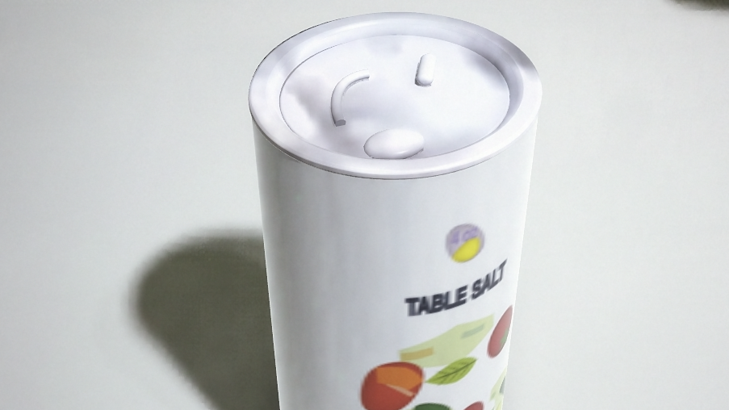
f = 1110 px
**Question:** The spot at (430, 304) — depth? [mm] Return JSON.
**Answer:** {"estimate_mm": 159}

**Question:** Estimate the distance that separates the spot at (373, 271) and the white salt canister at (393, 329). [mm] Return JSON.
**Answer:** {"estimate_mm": 12}

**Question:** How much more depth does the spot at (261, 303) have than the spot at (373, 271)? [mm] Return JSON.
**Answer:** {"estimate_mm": 97}

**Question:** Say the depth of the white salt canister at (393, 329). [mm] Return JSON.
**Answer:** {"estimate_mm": 162}

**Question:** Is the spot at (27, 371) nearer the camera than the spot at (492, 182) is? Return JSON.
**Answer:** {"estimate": false}

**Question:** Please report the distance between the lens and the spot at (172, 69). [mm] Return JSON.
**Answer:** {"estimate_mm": 323}

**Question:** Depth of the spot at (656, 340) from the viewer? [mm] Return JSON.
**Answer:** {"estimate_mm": 242}

